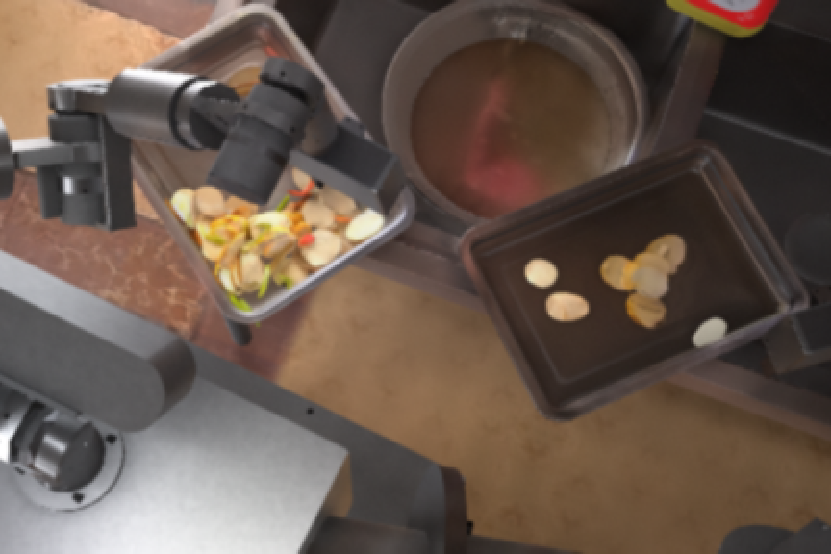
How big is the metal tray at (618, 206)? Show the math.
Real size ≈ 34.9 cm
Opposite edges: (498, 334), (763, 217)
Size in the image = √((763 - 498)² + (334 - 217)²) = 290 px
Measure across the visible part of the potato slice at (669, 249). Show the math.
Real size ≈ 4.4 cm
Opposite edges: (656, 238), (684, 263)
Size in the image = √((684 - 656)² + (263 - 238)²) = 38 px
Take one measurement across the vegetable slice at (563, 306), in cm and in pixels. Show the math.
Real size ≈ 4.9 cm
Opposite edges: (546, 306), (588, 306)
Size in the image = 588 - 546 = 42 px
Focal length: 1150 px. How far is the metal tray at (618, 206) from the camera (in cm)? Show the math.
Depth = focal length · real size / size in the image = 1150 · 34.9 / 290 = 138.4 cm
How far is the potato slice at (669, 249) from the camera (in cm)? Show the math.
Depth = focal length · real size / size in the image = 1150 · 4.4 / 38 = 133.2 cm
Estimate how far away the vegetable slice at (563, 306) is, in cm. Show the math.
Depth = focal length · real size / size in the image = 1150 · 4.9 / 42 = 134.2 cm
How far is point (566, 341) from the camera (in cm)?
132.8
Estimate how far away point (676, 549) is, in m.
2.11
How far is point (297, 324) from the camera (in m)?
2.23
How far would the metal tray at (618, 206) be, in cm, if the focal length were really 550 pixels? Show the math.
Depth = focal length · real size / size in the image = 550 · 34.9 / 290 = 66.2 cm
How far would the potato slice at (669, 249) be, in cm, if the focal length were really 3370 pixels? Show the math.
Depth = focal length · real size / size in the image = 3370 · 4.4 / 38 = 390.2 cm
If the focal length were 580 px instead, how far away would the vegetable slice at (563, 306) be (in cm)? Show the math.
Depth = focal length · real size / size in the image = 580 · 4.9 / 42 = 67.7 cm
